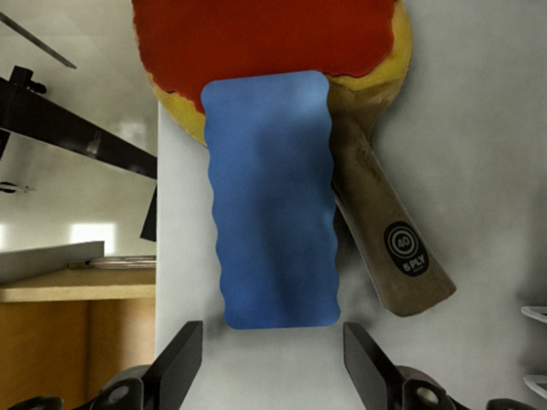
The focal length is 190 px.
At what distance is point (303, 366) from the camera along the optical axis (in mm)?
106

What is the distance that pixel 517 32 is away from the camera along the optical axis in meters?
0.121

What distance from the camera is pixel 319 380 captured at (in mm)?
105

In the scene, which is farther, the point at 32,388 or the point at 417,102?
the point at 32,388

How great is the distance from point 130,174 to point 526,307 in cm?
123.4

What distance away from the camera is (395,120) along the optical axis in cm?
11.6

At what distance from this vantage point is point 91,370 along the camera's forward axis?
0.839 feet

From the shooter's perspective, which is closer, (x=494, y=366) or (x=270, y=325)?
(x=270, y=325)

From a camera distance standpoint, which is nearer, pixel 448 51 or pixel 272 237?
pixel 272 237

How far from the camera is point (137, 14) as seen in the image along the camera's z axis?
106 mm

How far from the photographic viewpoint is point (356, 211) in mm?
92

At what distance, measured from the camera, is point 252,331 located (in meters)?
0.106

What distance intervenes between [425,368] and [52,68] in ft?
5.618

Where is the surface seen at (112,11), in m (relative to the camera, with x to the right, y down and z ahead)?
(-0.854, -1.026, 1.027)

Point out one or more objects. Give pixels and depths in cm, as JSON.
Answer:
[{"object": "blue board eraser", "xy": [251, 173], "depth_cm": 8.0}]

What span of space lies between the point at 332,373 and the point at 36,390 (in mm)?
312

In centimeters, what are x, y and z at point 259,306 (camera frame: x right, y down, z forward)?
(-0.6, 4.4, 8.4)

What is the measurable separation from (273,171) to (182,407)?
0.133m
